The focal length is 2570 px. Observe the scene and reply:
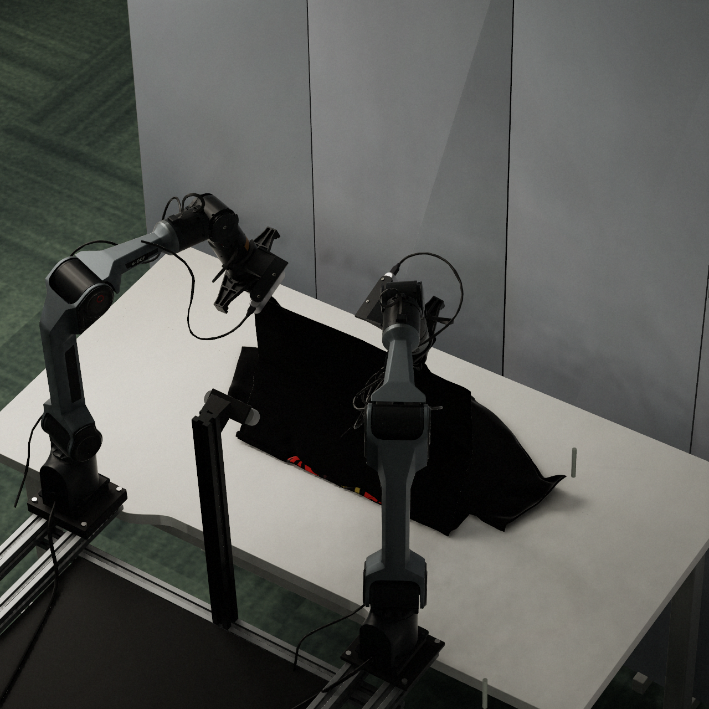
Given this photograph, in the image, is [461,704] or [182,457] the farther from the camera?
[461,704]

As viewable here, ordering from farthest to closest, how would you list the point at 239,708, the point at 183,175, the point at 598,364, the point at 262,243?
1. the point at 183,175
2. the point at 598,364
3. the point at 262,243
4. the point at 239,708

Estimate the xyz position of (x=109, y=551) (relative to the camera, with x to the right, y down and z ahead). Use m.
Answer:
(-0.500, 0.404, 5.253)

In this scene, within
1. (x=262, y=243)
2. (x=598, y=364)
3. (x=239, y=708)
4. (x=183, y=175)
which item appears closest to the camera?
(x=239, y=708)

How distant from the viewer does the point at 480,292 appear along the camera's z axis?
458.5 centimetres

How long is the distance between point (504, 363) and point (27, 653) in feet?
3.60

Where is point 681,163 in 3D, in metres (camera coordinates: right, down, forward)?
(0.523, -0.306, 4.107)

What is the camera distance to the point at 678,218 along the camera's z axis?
418.2cm

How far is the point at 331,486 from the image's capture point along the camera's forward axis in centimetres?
432.8

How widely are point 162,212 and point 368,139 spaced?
1.952ft

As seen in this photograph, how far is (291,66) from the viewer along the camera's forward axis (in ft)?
14.72

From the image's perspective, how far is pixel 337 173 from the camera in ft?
15.03

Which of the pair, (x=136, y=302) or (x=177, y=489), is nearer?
(x=177, y=489)

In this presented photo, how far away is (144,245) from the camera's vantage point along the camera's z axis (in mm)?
4011

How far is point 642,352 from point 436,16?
2.248 ft

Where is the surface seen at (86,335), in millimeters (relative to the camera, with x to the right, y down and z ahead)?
(-483, -33, 4621)

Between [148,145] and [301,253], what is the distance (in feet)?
1.19

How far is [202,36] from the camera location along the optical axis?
180.17 inches

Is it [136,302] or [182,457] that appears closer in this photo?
[182,457]

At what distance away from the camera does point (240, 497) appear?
4.32 meters

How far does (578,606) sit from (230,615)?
557 millimetres

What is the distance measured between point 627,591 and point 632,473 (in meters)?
0.27

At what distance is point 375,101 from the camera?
4.43 metres
